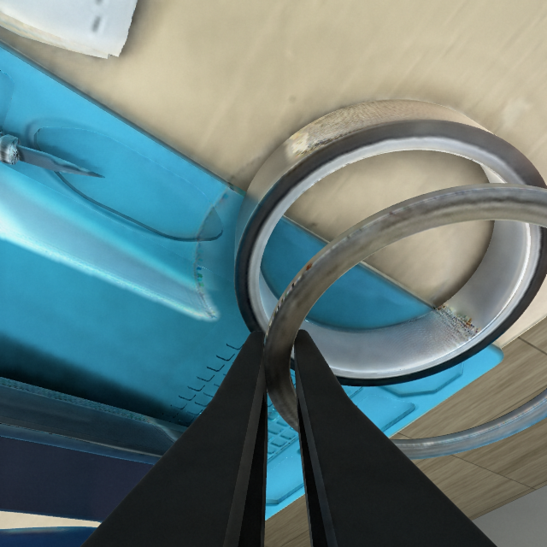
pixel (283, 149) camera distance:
12 cm
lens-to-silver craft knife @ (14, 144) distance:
12 cm
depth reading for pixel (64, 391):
19 cm
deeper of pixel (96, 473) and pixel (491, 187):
Pixel (96, 473)
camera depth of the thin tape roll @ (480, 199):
8 cm
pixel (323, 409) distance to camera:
7 cm
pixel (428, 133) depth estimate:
10 cm
